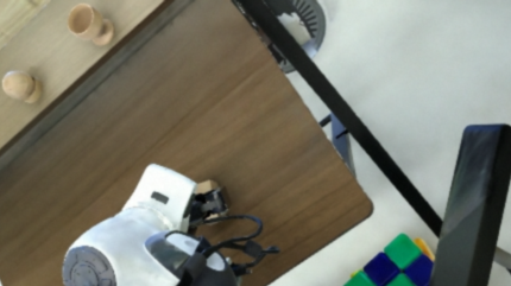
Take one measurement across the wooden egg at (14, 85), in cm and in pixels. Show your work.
Physical size ≈ 4.7 cm
Edges: (2, 85), (34, 85)
Size in pixels = 34 − 2 = 32 px
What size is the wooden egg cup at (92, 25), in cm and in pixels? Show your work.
Physical size ≈ 7.1 cm
Edges: (69, 13), (113, 36)
Size in pixels = √((113 − 69)² + (36 − 13)²) = 50 px
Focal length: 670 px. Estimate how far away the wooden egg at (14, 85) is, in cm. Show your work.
Distance = focal length × physical size / size in pixels = 670 × 4.7 / 32 = 98.4 cm
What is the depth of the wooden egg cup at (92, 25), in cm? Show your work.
Distance = focal length × physical size / size in pixels = 670 × 7.1 / 50 = 95.1 cm
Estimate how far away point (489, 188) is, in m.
0.544
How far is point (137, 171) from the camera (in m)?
1.114
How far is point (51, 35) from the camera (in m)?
1.057
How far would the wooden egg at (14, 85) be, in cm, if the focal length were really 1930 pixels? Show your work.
Distance = focal length × physical size / size in pixels = 1930 × 4.7 / 32 = 283.5 cm
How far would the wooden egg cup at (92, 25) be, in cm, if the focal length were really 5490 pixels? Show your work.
Distance = focal length × physical size / size in pixels = 5490 × 7.1 / 50 = 779.6 cm
